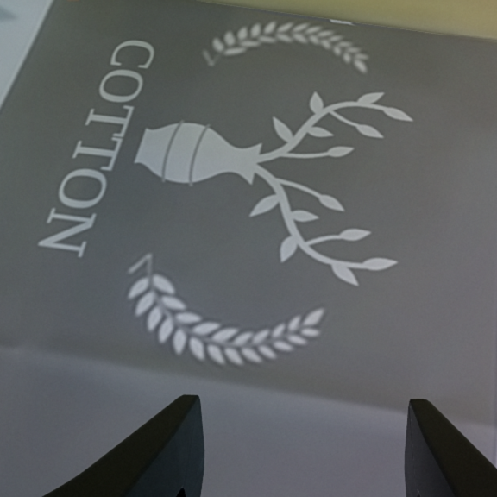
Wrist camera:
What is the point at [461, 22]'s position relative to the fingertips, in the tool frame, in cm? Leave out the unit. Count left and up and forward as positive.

(-8.7, 0.9, 37.8)

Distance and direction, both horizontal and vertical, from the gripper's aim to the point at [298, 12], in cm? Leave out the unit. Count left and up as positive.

(1.9, 1.2)

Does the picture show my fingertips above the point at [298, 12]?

no

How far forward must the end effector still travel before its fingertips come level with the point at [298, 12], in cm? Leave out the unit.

39.3

